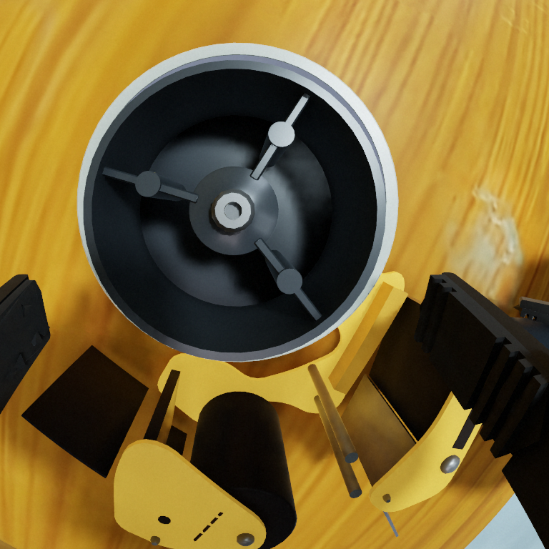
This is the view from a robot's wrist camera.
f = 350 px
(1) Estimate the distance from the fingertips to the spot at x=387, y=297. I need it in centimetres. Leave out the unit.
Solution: 8.4
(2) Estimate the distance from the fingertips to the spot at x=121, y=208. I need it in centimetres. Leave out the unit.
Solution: 5.6
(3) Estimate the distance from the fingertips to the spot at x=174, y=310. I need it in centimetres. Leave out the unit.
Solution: 4.1
